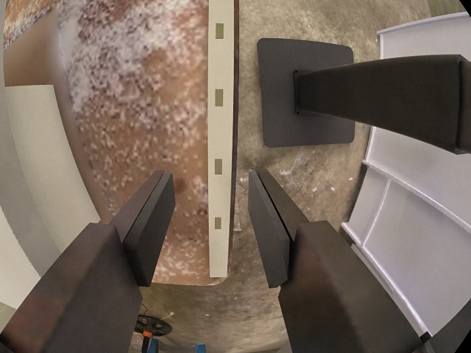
### Work out how far the gripper fingertips are from the off-white trim strip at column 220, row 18. Measure in m.
The fingertips are 0.086 metres from the off-white trim strip.

### Work out where to send the fingers, relative to themselves, to reach the spot at column 410, row 95. Measure in m.
0.358 metres to the right, 0.082 metres up and 0.193 metres forward.

### Is my end effector aligned on the spot at column 73, row 191 inside 0.044 metres?
no

### Gripper needs to face the spot at column 390, row 85. What's the shift across and up/down, in m?
Roughly 0.357 metres to the right and 0.099 metres up.

### From the tips of the fingers, how far forward along the approach axis is the spot at column 73, row 191, in m?
Roughly 0.027 metres ahead of the tips.

### By how much should the gripper move forward to bring its tips level with the spot at column 390, row 85, in m?
The spot at column 390, row 85: 0.249 metres.

